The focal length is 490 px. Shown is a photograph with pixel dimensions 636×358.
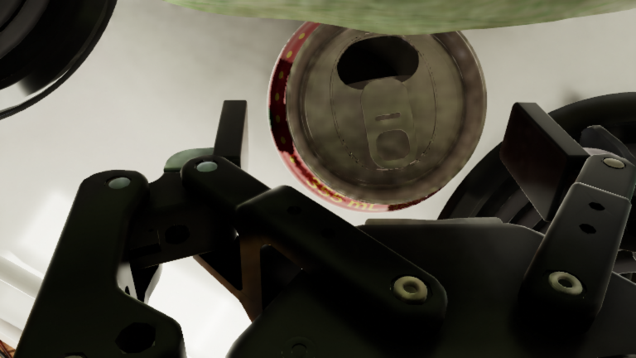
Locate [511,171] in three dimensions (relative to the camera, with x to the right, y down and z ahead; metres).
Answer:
(0.063, -0.002, 0.160)

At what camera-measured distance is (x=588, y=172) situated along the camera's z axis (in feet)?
0.380

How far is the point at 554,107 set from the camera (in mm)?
261

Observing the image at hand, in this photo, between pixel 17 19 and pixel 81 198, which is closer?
pixel 81 198

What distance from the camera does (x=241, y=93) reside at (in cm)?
24.9

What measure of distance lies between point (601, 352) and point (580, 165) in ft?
0.217

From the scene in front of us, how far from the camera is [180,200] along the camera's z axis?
0.110 meters

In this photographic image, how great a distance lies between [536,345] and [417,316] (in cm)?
2.0

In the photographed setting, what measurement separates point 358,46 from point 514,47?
8.8 cm

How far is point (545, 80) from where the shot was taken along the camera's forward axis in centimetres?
25.9

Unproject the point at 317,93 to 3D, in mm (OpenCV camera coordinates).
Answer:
(0, -24, 135)

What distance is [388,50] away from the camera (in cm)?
21.3

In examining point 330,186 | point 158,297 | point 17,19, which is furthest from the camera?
point 158,297

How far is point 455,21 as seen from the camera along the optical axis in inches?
3.93

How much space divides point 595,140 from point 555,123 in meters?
0.109

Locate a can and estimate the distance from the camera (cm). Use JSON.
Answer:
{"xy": [411, 115], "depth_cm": 13.6}

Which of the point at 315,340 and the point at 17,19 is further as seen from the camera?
the point at 17,19

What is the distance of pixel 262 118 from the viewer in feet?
0.823
